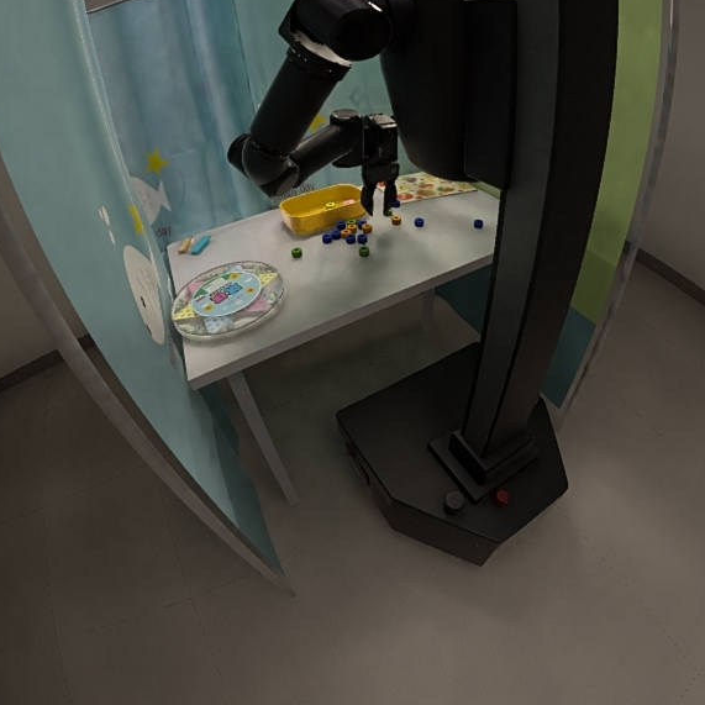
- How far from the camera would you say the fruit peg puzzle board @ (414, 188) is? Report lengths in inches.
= 49.1
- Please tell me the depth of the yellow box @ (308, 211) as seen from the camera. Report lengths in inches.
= 46.8
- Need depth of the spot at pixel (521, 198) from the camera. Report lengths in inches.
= 19.5
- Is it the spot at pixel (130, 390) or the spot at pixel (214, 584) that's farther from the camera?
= spot at pixel (214, 584)
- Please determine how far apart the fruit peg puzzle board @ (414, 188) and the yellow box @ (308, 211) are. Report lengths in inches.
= 14.6
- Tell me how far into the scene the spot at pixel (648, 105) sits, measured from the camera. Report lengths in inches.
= 22.4
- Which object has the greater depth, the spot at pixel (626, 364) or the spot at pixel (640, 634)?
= spot at pixel (626, 364)
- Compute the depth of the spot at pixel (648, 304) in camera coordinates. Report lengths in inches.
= 72.2
